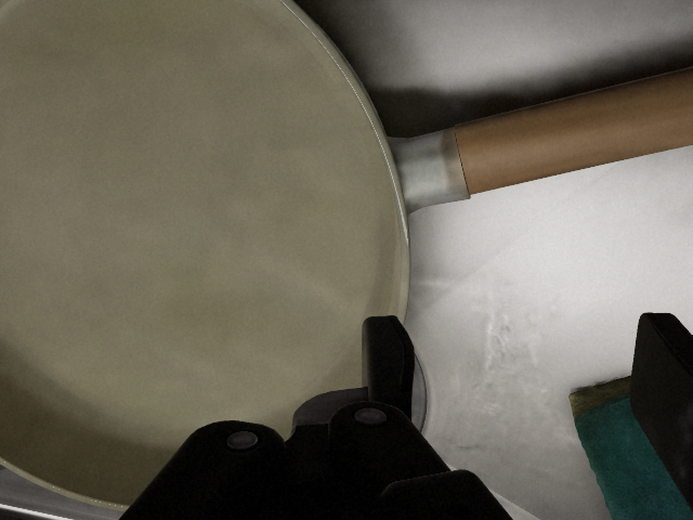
Guess how far the spot at (468, 222) is from the lens. (in cm) Answer in JSON.
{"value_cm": 39.2}

Guess how far the spot at (657, 367) is from the lens. (in cm) Answer in JSON.
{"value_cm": 15.4}

Guess how far the spot at (29, 23) is from the lens. (in cm) Answer in JSON.
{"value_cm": 40.6}

